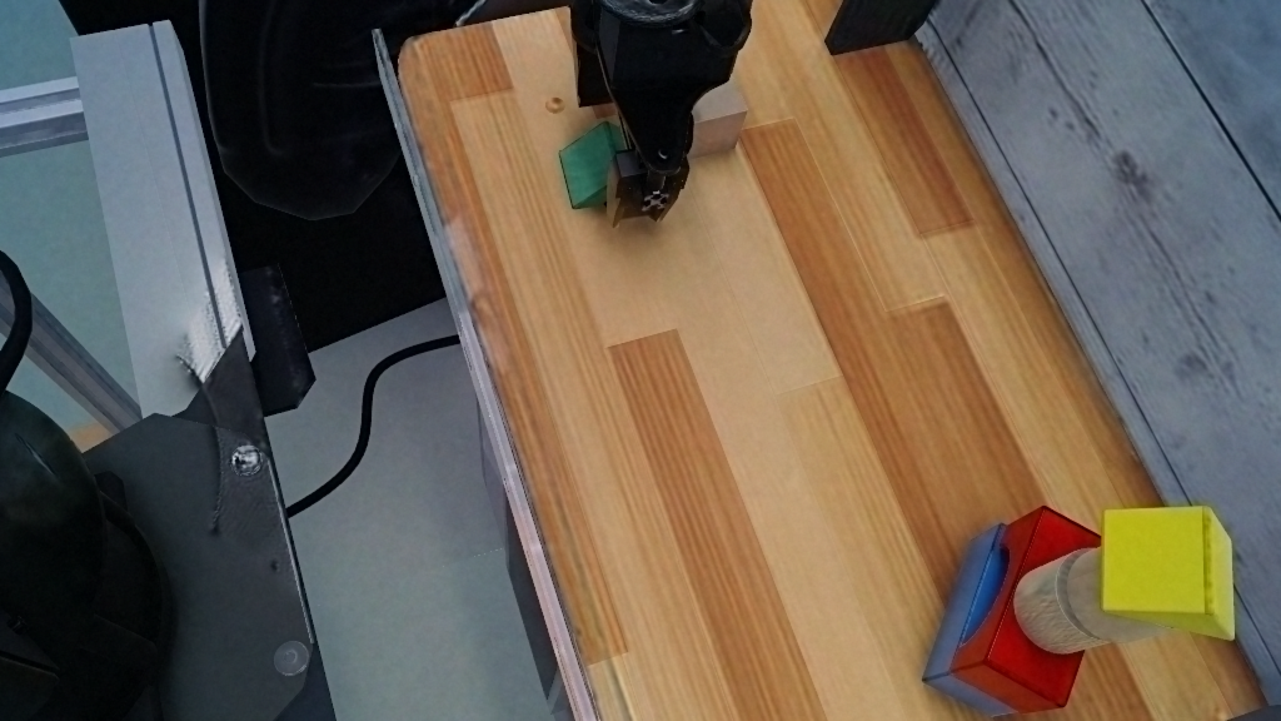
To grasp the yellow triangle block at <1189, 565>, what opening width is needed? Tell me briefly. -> Roughly 3.6 cm.
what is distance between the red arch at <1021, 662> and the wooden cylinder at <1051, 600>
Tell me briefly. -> Roughly 3.0 cm in a straight line.
